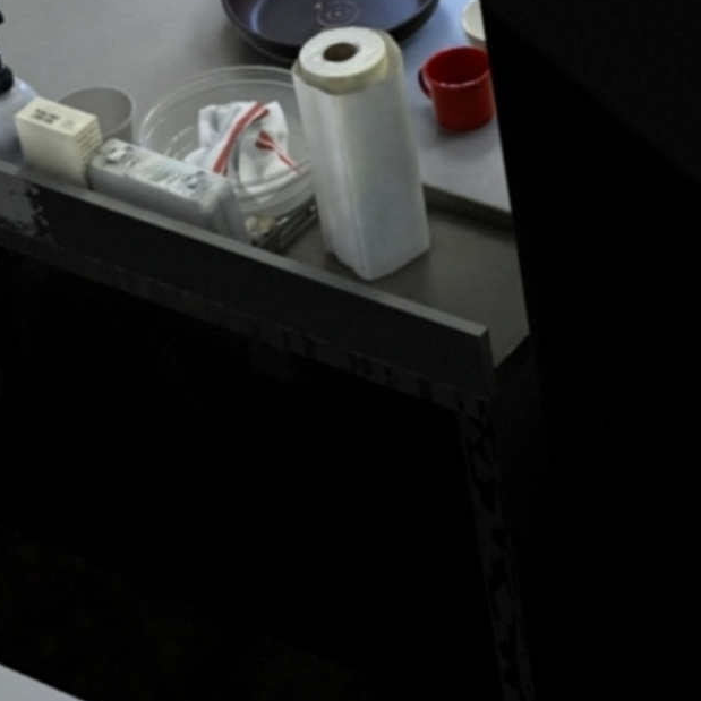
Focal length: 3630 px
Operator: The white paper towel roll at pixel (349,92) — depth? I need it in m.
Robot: 4.4 m
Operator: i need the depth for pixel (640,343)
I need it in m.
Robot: 4.1 m
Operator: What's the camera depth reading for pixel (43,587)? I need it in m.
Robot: 5.5 m
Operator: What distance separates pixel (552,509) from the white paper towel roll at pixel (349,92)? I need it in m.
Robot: 0.6 m
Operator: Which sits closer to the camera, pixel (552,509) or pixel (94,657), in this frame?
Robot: pixel (552,509)
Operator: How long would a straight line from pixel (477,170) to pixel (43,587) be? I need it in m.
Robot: 1.2 m
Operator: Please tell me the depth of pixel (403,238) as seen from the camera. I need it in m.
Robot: 4.5 m
